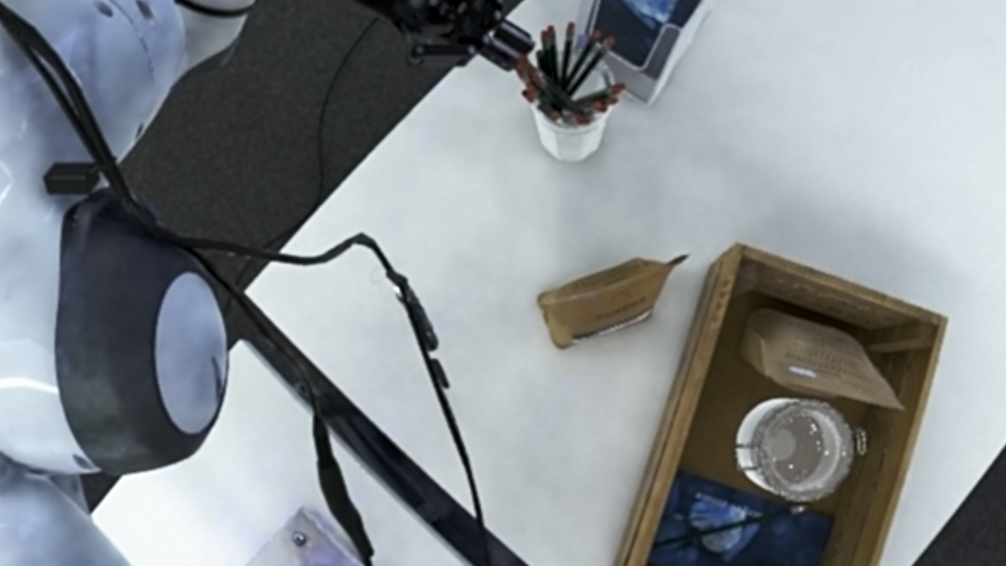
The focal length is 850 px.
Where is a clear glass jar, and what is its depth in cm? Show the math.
Position in the image: (806, 454)
Endpoints: (766, 488), (827, 404)
Size in pixels = sqrt((827 - 766)^2 + (488 - 404)^2) = 104 px
True size ≈ 9.6 cm
Depth = focal length * true size / size in pixels = 850 * 9.6 / 104 = 78.5 cm
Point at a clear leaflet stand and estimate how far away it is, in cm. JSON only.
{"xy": [636, 85], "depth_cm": 88.2}
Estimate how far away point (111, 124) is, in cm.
34.1
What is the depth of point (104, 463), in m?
0.297
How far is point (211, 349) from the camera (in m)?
0.327
